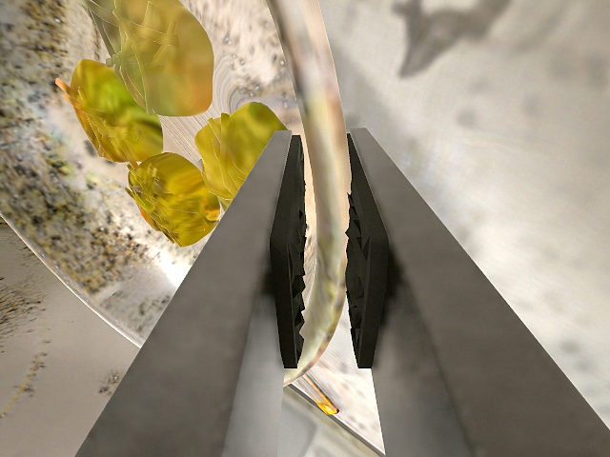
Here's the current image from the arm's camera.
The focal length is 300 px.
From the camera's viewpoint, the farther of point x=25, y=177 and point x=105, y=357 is point x=105, y=357.
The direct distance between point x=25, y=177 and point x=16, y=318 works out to 0.163 metres.
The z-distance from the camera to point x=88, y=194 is 0.189 metres.
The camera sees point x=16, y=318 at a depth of 0.260 metres.
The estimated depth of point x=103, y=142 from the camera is 0.150 metres.
